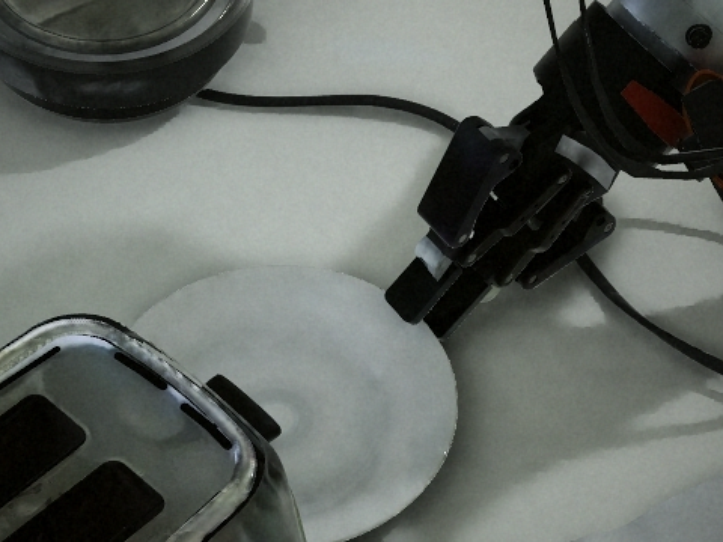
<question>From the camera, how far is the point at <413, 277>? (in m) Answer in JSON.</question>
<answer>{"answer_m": 1.81}</answer>
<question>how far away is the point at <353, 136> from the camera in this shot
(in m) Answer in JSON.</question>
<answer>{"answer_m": 1.93}</answer>
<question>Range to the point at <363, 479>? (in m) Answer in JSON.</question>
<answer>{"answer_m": 1.79}</answer>
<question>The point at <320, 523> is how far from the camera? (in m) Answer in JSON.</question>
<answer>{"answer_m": 1.76}</answer>
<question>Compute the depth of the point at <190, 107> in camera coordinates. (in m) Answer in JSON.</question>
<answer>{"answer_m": 1.94}</answer>
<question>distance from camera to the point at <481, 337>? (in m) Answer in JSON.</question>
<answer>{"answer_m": 1.85}</answer>
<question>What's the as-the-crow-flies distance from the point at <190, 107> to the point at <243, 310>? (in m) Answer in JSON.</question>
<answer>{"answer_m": 0.15}</answer>
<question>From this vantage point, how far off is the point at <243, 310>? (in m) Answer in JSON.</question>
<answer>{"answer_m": 1.85}</answer>
